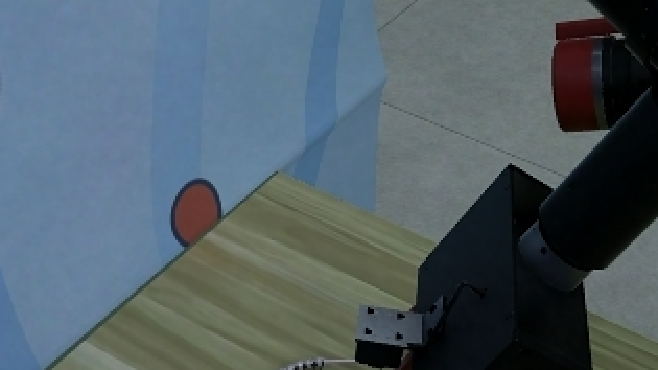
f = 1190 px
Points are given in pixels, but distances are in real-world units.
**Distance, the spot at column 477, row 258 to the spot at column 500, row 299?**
around 5 cm

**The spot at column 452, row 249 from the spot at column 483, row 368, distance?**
around 12 cm

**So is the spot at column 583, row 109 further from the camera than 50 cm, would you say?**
yes

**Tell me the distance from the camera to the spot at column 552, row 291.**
around 55 cm

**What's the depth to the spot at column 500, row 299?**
around 54 cm

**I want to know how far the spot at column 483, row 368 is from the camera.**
around 52 cm

